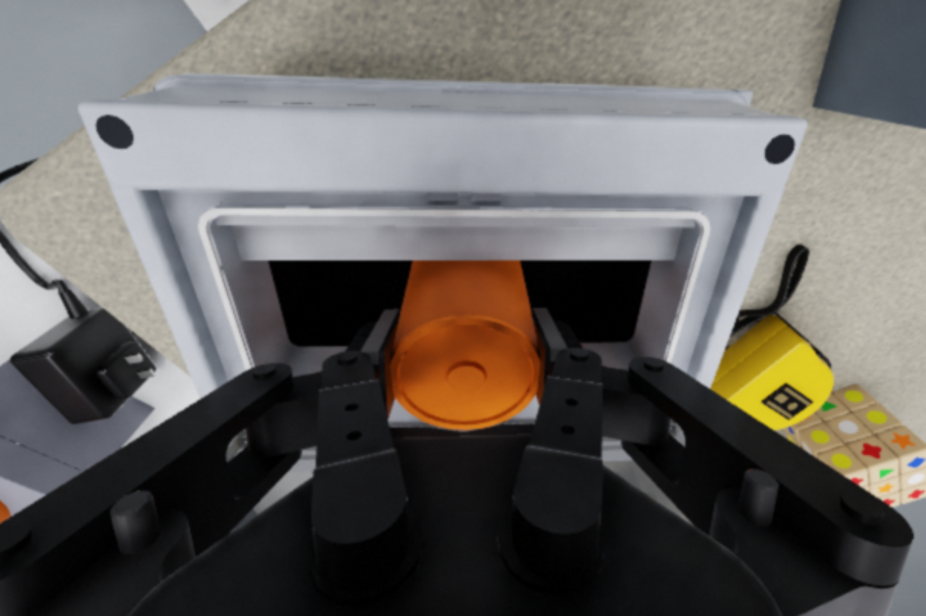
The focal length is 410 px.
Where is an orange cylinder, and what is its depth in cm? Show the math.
Location: (445, 360)
Edges: (465, 260), (465, 430)
Span in the image = 430 - 260 = 170 px
True span: about 5.7 cm
Depth = focal length * true span / span in the image = 410 * 5.7 / 170 = 13.7 cm
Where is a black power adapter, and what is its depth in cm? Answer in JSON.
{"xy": [98, 376], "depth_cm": 26.7}
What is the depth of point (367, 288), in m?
0.24
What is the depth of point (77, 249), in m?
0.22
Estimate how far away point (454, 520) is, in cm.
6.3
